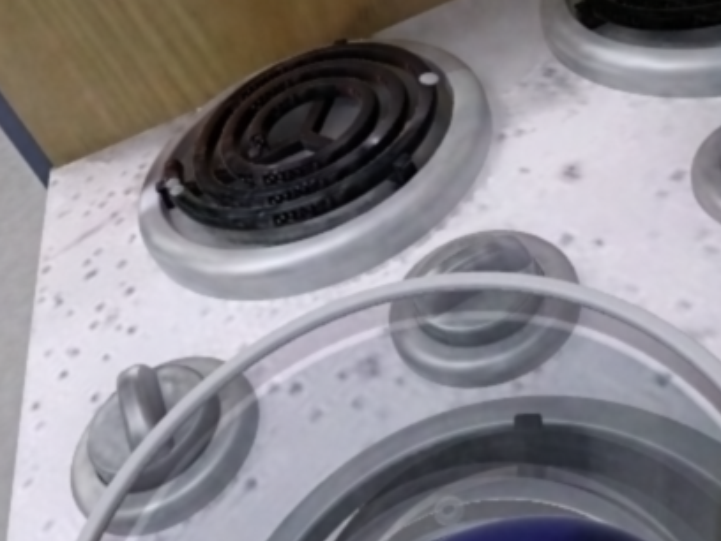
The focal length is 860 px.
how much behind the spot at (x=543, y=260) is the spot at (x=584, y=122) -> 1.8 inches
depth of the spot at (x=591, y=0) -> 11.8 inches
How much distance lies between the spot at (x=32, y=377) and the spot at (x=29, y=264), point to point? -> 50.5 inches
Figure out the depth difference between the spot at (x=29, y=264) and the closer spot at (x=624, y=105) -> 47.5 inches
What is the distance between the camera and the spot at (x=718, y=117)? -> 10.3 inches
